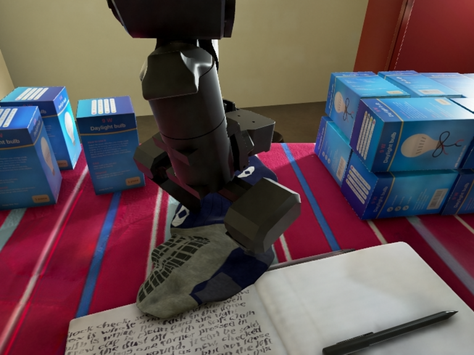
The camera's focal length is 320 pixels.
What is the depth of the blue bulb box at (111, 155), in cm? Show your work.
Physical size ≈ 13.0 cm
Opposite edges: (102, 98), (118, 191)
Size in pixels = sqrt((118 - 102)^2 + (191 - 98)^2) = 94 px
Depth = focal length * physical size / size in pixels = 320 * 13.0 / 94 = 44.3 cm
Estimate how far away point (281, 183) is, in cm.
47.6
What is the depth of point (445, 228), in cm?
40.2
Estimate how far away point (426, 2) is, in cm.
121.1
